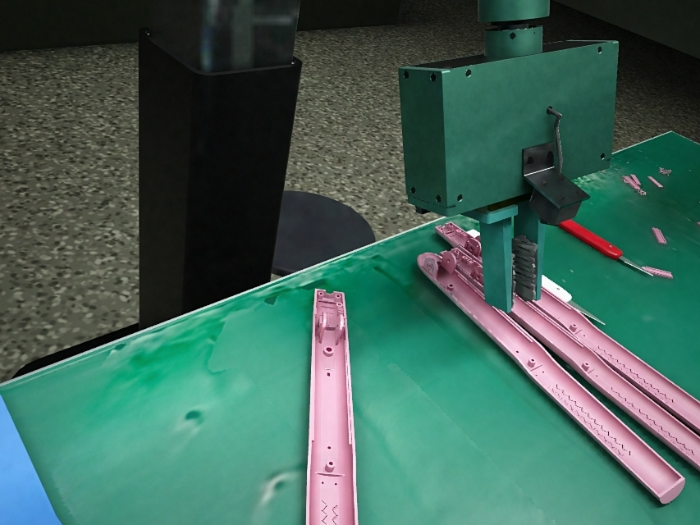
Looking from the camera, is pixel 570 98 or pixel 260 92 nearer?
pixel 570 98

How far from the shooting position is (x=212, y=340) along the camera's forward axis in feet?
1.498

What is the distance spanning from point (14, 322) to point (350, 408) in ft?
4.950

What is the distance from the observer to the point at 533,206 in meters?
0.415

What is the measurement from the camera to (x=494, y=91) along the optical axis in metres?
0.382

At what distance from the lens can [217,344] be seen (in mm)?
454

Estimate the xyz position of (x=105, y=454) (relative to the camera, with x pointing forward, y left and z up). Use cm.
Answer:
(36.9, 13.9, -10.9)

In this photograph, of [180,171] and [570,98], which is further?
[180,171]

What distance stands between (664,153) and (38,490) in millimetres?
903

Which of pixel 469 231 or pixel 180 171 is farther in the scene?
pixel 180 171

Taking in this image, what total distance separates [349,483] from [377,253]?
0.250m

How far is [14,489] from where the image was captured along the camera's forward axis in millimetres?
339

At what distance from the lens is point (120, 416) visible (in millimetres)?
392

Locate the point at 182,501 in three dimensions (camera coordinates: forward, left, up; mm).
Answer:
(354, 91, -131)

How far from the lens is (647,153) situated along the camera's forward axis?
91.8cm

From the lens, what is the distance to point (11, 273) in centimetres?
179.9

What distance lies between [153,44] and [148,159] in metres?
0.144
